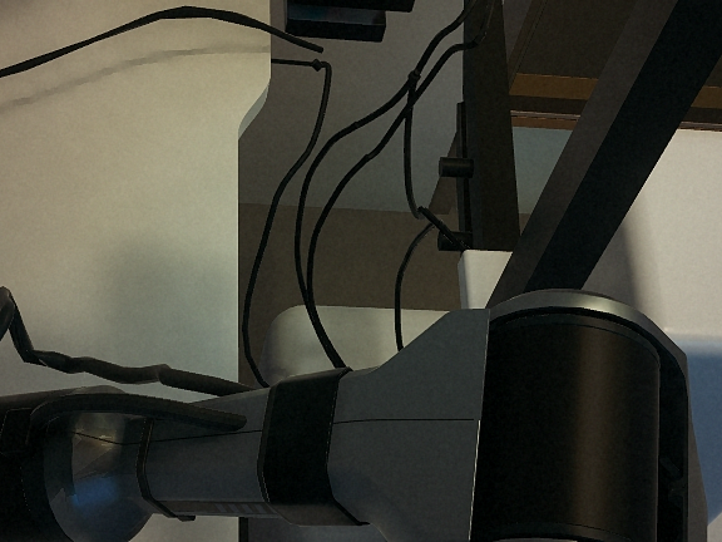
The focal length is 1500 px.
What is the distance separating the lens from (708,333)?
913 millimetres

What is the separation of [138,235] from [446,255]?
969 millimetres

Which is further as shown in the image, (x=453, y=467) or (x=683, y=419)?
(x=683, y=419)

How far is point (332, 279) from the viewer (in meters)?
1.904

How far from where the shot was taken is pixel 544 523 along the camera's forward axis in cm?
43.6

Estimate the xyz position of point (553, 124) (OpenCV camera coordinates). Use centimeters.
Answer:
(23.3, -17.7, 182.5)

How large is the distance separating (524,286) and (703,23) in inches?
10.22

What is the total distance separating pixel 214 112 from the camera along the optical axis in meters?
1.081

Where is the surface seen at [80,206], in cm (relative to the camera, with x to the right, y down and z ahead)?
(-19.1, -4.4, 102.3)

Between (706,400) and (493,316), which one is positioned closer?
(493,316)

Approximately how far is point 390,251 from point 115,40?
88.1 centimetres

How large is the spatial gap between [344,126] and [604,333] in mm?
1358

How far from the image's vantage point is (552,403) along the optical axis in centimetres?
45.6

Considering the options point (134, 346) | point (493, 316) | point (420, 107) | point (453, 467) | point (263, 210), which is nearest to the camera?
point (453, 467)

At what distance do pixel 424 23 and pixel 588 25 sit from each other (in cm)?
18.2

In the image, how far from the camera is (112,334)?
0.978 metres

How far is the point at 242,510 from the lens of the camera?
494 millimetres

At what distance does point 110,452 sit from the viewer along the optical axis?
507 mm

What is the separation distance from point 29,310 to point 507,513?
595 millimetres

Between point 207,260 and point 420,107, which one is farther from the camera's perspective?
point 420,107

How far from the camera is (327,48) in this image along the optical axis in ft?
5.527

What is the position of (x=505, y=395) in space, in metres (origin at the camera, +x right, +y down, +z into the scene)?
(0.045, 0.039, 0.465)

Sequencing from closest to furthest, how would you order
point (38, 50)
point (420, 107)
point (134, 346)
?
point (134, 346) → point (38, 50) → point (420, 107)
